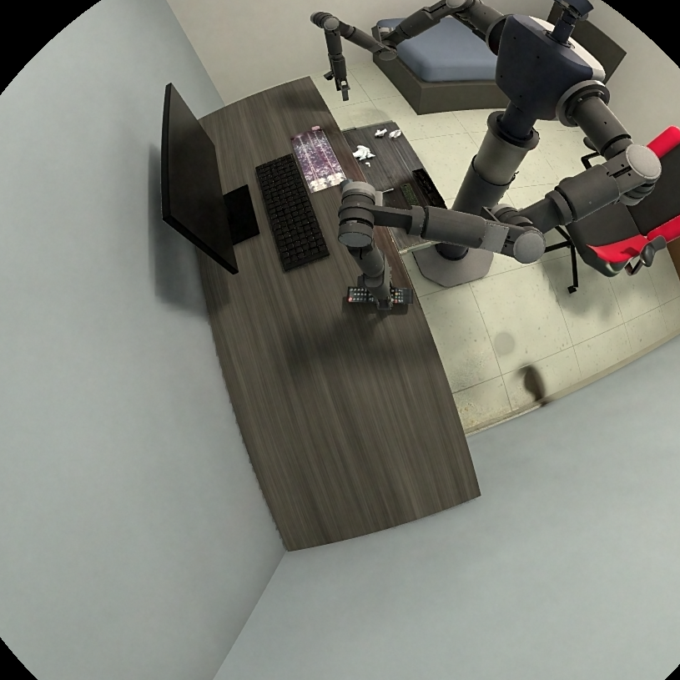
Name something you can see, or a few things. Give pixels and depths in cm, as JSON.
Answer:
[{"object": "black red gaming chair", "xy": [602, 229], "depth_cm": 111.9}, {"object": "monitor", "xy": [182, 146], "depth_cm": 57.1}, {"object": "keyboard", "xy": [287, 224], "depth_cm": 88.1}]

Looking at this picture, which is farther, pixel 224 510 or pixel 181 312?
pixel 181 312

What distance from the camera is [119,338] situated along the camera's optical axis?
47.5cm

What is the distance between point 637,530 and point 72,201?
122.6 cm

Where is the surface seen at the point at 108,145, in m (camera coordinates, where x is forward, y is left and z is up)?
(0.513, 0.587, 0.509)

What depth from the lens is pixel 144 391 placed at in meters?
0.502

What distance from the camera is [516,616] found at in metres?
0.268

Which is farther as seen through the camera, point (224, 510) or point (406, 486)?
point (406, 486)

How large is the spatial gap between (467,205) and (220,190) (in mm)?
983

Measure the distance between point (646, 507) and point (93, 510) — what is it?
0.962 meters

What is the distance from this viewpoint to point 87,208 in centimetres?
43.3

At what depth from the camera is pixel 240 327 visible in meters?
0.866

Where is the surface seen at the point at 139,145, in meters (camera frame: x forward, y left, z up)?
(0.668, 0.612, 0.609)

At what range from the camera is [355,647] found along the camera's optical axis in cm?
31.7

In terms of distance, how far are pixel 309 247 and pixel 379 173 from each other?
0.441 m

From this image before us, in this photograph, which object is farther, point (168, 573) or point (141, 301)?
point (141, 301)

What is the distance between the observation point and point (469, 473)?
0.737 m

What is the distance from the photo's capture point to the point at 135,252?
0.591 meters
